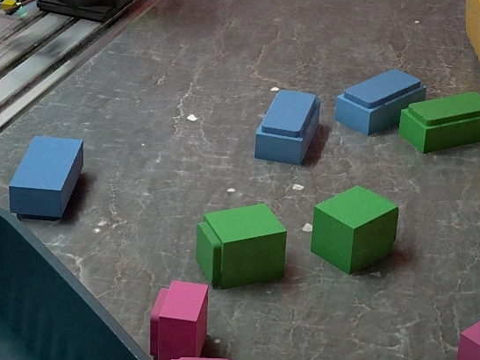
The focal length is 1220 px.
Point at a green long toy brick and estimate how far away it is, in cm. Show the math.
Pixel: (468, 117)
Opposite edges: (444, 97), (454, 147)
Size in pixels = √((454 − 444)² + (147 − 97)²) = 51 px
True size ≈ 3.7 cm
Depth = focal length × true size ÷ size in pixels = 1220 × 3.7 ÷ 51 = 88.5 cm
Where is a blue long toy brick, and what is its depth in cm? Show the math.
Pixel: (358, 102)
Opposite edges: (337, 121), (420, 83)
Size in pixels = √((420 − 337)² + (121 − 83)²) = 91 px
True size ≈ 6.8 cm
Depth = focal length × true size ÷ size in pixels = 1220 × 6.8 ÷ 91 = 91.2 cm
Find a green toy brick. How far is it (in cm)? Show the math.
Pixel: (356, 232)
Opposite edges: (310, 251), (398, 207)
Size in pixels = √((398 − 310)² + (251 − 207)²) = 98 px
True size ≈ 5.8 cm
Depth = focal length × true size ÷ size in pixels = 1220 × 5.8 ÷ 98 = 72.2 cm
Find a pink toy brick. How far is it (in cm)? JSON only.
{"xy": [182, 303], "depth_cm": 62.0}
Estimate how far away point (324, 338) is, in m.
0.651
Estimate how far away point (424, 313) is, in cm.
67.5
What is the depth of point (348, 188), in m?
0.793
